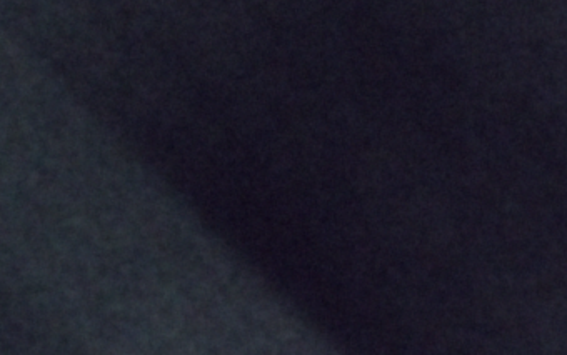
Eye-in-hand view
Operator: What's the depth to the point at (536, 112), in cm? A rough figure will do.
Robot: 99 cm
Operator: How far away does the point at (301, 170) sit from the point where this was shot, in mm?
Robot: 1000 mm
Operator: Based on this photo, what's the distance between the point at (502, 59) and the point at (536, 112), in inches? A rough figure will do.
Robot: 3 in
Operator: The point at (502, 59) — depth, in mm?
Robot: 1014 mm
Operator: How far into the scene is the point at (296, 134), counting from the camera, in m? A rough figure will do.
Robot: 1.01 m
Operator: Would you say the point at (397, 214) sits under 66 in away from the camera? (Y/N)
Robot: Y
